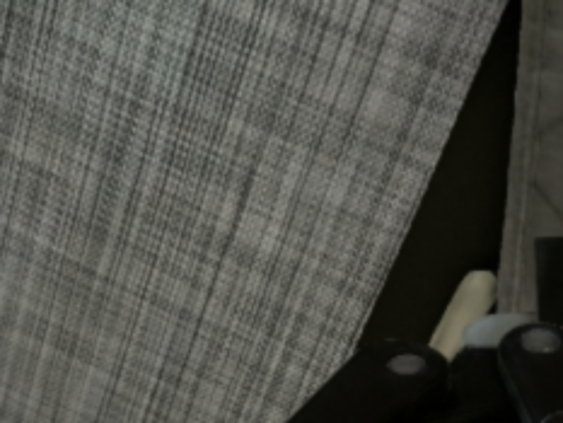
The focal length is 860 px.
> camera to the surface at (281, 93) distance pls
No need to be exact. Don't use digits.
thirty-three centimetres
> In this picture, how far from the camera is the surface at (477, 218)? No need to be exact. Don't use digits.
thirty-two centimetres
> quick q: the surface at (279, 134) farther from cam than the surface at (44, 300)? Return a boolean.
false
